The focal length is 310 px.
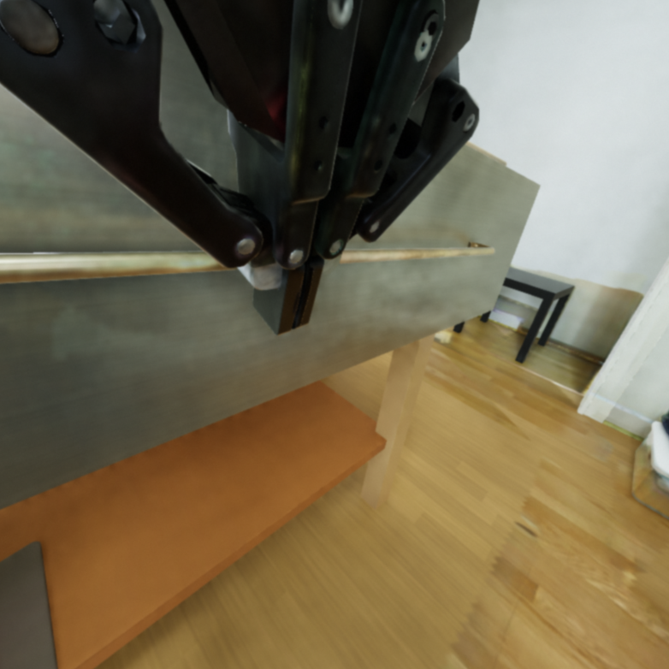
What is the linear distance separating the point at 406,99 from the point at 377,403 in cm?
129.8

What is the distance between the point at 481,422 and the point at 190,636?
115.2 cm

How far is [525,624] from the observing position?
2.009 ft

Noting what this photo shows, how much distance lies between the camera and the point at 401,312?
275mm

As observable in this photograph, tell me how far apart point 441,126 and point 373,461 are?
0.826 metres

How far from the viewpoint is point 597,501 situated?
0.915 meters

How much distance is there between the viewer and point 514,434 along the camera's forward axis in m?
1.196

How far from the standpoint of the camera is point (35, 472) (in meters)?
0.136

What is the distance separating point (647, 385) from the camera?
1.179m

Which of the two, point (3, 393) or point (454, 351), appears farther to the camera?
point (454, 351)

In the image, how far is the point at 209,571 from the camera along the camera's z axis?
0.478m

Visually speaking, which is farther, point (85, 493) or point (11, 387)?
point (85, 493)

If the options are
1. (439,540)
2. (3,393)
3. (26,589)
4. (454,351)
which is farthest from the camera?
(454,351)

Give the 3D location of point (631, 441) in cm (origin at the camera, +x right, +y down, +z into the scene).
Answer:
(139.2, 49.8, 121.6)

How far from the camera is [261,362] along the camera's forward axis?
0.623 feet

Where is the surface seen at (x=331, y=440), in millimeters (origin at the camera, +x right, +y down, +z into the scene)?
(6, 262, 738)

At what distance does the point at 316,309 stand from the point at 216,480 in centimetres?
56.1
